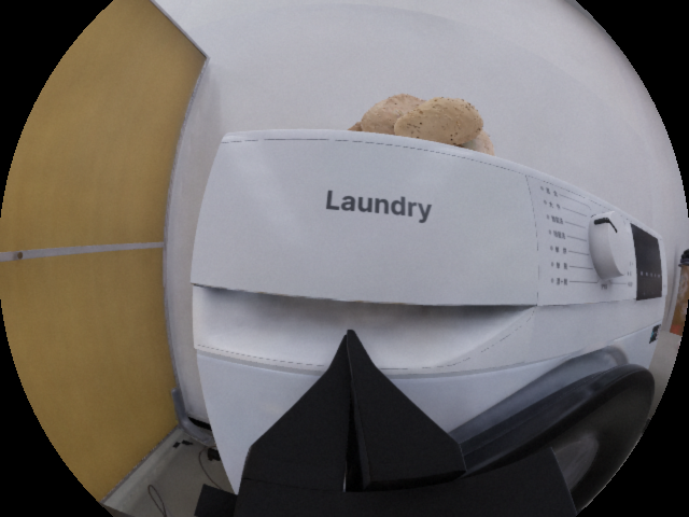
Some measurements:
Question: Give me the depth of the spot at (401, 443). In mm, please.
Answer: about 36 mm

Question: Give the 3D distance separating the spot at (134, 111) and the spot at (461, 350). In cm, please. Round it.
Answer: about 75 cm

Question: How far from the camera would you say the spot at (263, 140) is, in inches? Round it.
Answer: about 5 in

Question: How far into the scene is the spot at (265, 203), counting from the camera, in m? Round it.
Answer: about 0.11 m

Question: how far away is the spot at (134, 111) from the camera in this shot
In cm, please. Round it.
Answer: about 34 cm

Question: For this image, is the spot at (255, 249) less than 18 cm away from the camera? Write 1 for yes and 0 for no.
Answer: 1

